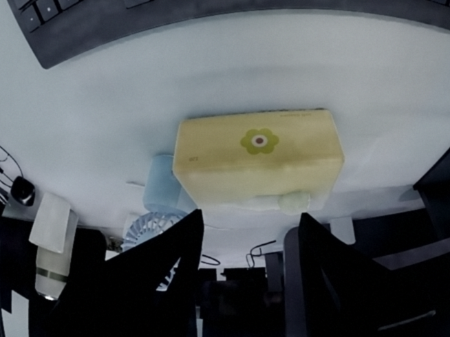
pointing line of jaws within 1.6 in of the yellow tissue box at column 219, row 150
Answer in JSON.
=> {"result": true}
pointing line of jaws within 2 in of the surface at column 290, row 163
Answer in JSON.
=> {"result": true}
pointing line of jaws within 2 in of the surface at column 237, row 9
Answer in JSON.
=> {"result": false}
Which side of the fingers is the white cup on, and how far over, in inches? Answer in JSON. Positive means right.
=> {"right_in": -14.3}
The white cup - up or down from the gripper's centerline in the wrist image? Answer in JSON.
=> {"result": "down"}
If the gripper moves 1.7 in in the direction it points, is it still short of the white cup, or not? Answer in JSON.
=> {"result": true}
